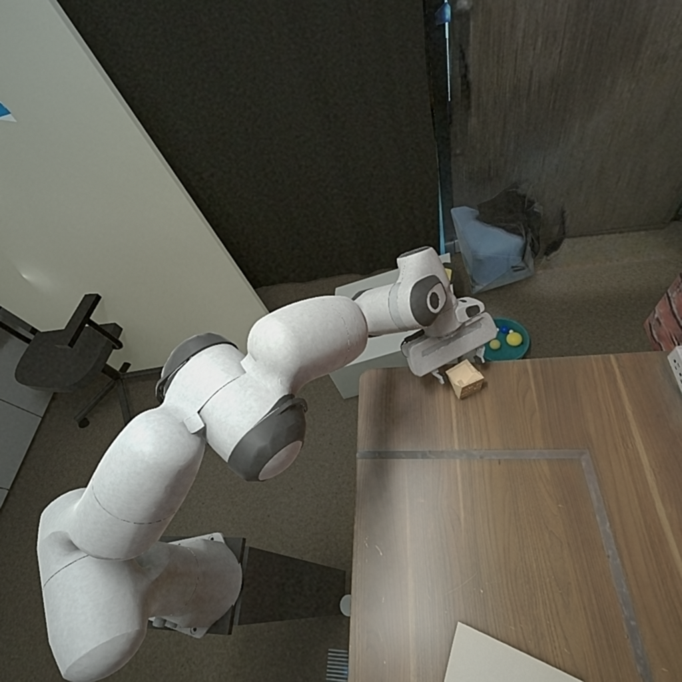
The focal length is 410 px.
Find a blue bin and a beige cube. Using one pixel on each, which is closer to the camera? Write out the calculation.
Blue bin: pixel (505, 255), depth ≈ 172.6 cm
Beige cube: pixel (463, 377), depth ≈ 89.0 cm
Compare the depths: 89.0 < 172.6
Answer: beige cube
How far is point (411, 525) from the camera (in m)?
0.818
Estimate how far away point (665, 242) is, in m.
1.982
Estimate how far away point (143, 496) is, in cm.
45.2
